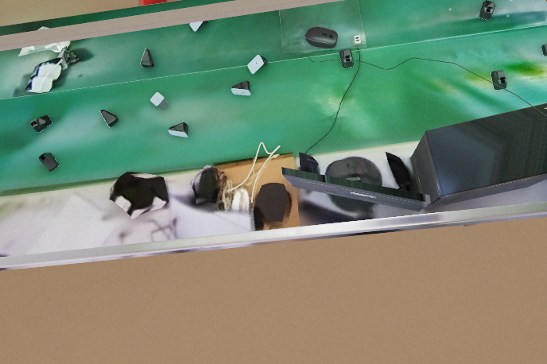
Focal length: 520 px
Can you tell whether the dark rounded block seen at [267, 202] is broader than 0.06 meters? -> yes
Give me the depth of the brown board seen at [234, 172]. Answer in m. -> 1.88
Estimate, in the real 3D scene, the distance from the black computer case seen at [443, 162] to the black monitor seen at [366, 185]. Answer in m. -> 0.22
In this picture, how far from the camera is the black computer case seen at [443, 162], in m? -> 1.42
